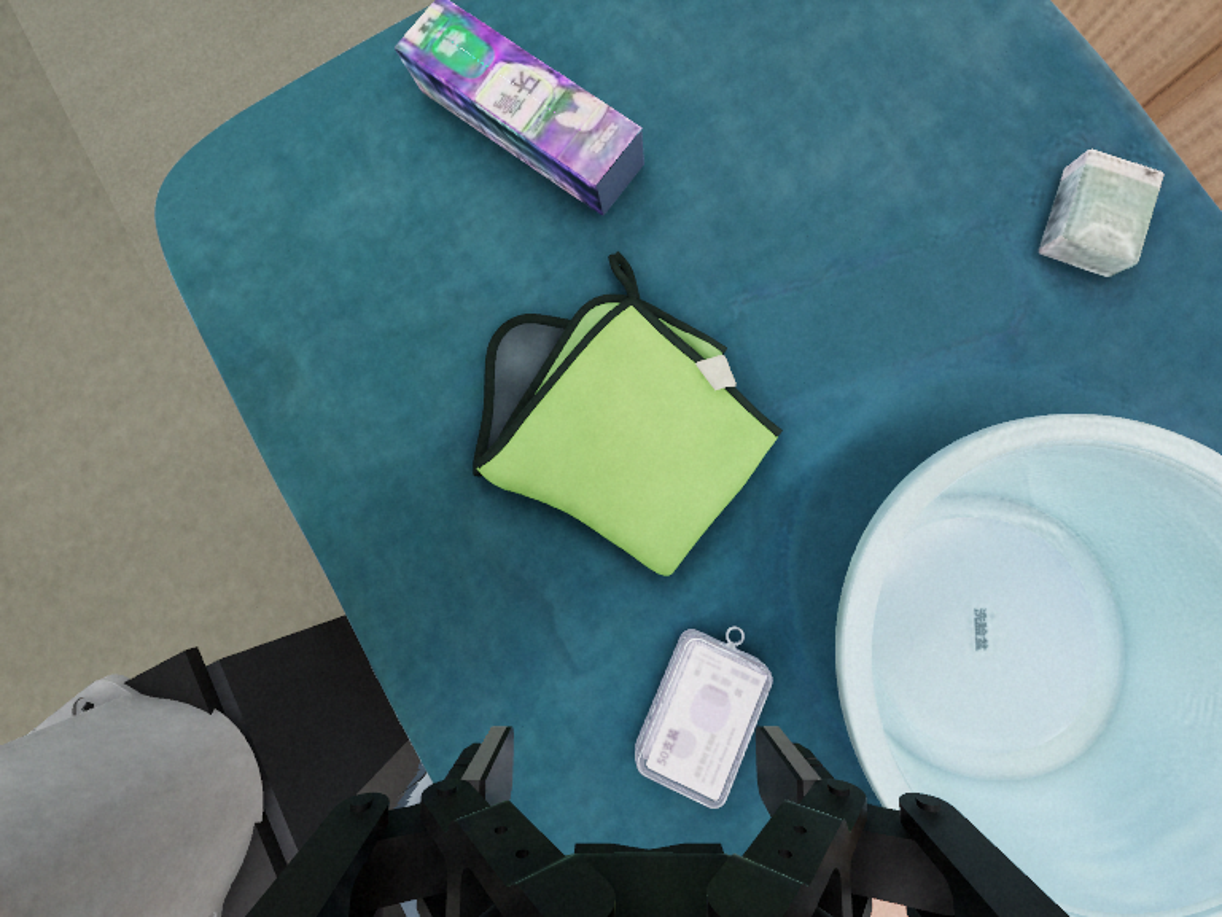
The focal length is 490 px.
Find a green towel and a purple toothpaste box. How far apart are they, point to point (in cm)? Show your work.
Green towel: pixel (638, 386), depth ~ 33.7 cm
Purple toothpaste box: pixel (570, 140), depth ~ 33.6 cm
Difference in the image plane ~ 17.3 cm
Depth difference = 33.7 - 33.6 = 0.1 cm
Straight-line distance = sqrt(difference in the image plane**2 + depth difference**2) = sqrt(17.3**2 + 0.1**2) = 17.3 cm
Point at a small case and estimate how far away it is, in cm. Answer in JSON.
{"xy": [692, 707], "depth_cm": 30.7}
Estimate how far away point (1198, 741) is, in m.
0.282
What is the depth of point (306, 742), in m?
0.377
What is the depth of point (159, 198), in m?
0.384
